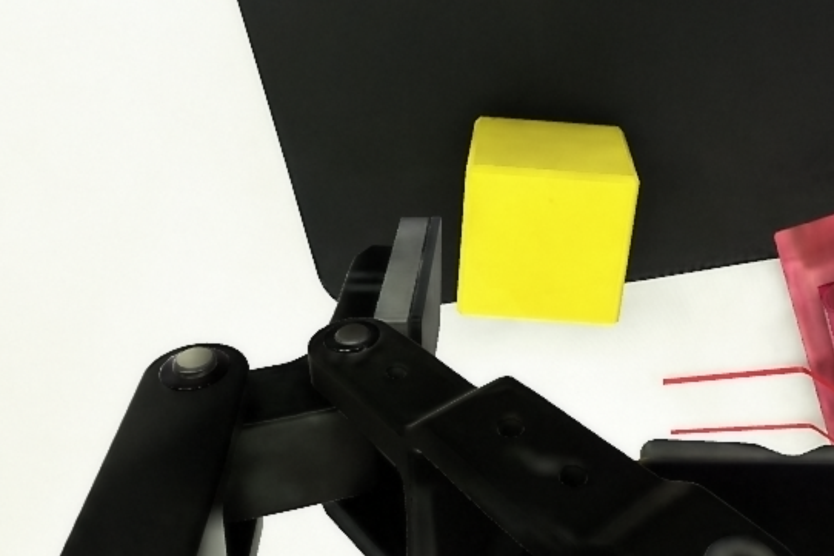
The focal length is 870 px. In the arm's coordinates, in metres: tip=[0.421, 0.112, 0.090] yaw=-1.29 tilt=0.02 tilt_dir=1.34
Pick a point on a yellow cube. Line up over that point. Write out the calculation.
Yellow cube: at (545, 265)
Going straight down, the gripper lands at: (606, 70)
Error right in the image ~ -0.020 m
Error up in the image ~ -0.046 m
Image right, in the arm's axes = (cos(yaw), sin(yaw)) = (cos(-1.29), sin(-1.29)) = (0.277, -0.961)
Image up, in the arm's axes = (-sin(yaw), cos(yaw)) = (0.961, 0.277)
Move = error right * image right + error up * image up = -0.020 * (0.277, -0.961) + (-0.046) * (0.961, 0.277) = (-0.050, 0.006) m
Target = tip + move = (0.421, 0.112) + (-0.050, 0.006) = (0.371, 0.118) m
Length of the move = sqrt((-0.050)**2 + 0.006**2) = 0.050 m
Lined up already (within 0.02 m)? 0.050 >= 0.02, so no
